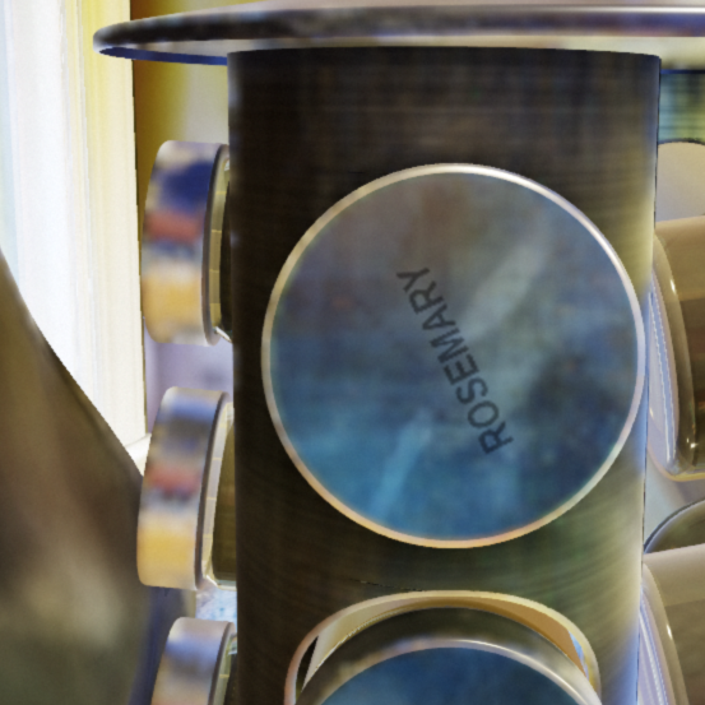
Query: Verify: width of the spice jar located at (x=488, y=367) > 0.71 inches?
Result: yes
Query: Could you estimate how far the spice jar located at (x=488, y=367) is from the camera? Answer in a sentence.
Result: From the viewpoint of this photo, the spice jar located at (x=488, y=367) is 5.1 inches away.
